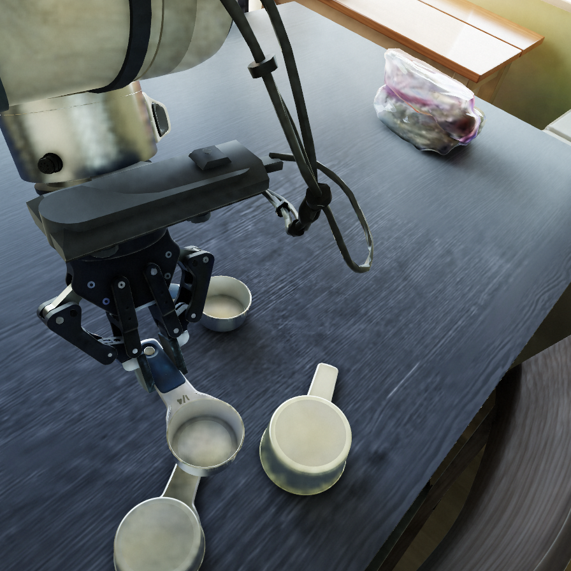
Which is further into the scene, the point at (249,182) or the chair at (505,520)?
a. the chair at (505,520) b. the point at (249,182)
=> a.
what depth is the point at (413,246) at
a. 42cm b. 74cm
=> b.
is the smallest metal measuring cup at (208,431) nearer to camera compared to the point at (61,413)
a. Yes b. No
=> a.
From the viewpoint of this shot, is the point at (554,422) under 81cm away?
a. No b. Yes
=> b.
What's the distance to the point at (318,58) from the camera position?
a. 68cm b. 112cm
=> b.
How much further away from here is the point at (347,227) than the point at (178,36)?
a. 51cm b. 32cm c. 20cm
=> a.
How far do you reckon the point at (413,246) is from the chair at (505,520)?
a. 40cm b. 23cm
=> a.
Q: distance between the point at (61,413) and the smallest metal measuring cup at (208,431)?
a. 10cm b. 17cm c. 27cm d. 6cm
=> b.
